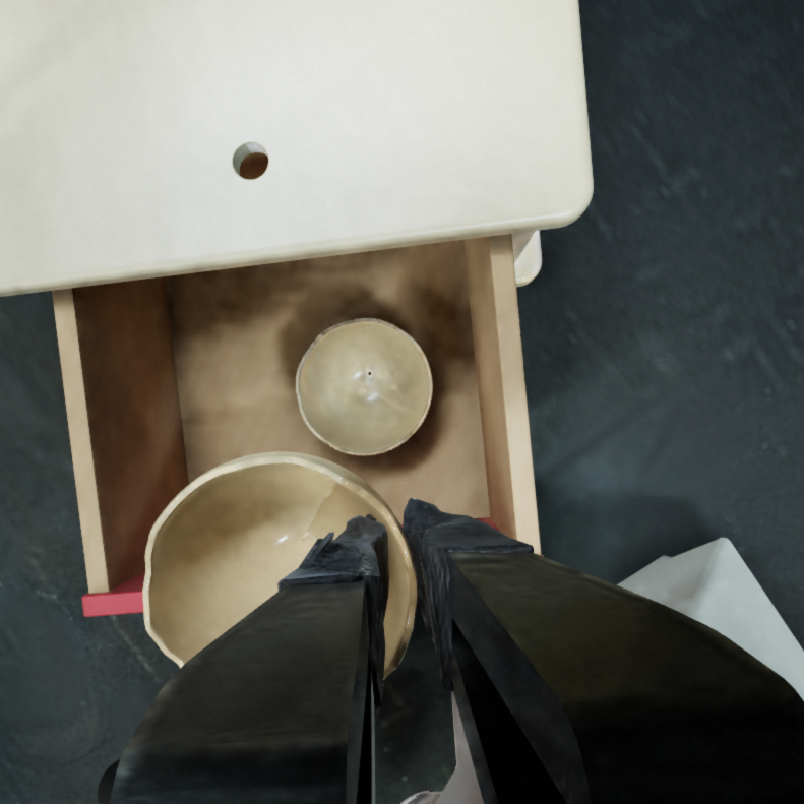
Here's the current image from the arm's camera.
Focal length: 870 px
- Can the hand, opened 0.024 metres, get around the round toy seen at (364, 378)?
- no
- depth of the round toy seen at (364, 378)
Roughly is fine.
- approximately 30 centimetres
